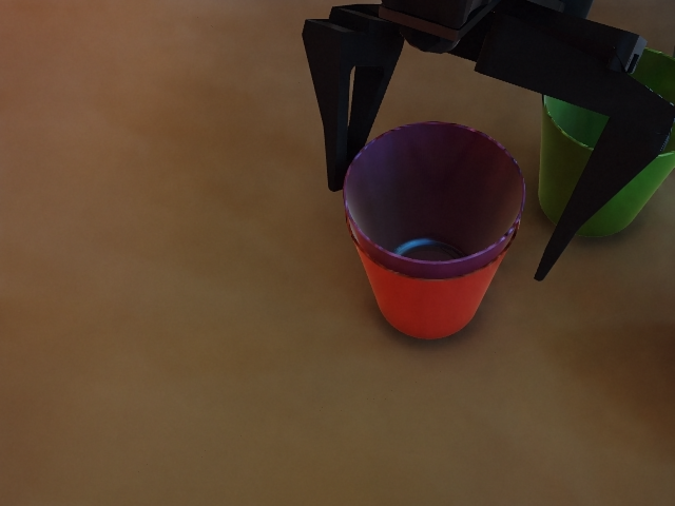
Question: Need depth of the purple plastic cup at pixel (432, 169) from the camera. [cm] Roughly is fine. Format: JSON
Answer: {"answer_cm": 33}

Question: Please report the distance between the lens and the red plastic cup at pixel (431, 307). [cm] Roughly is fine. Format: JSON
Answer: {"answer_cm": 30}

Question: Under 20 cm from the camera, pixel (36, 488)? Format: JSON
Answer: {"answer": false}

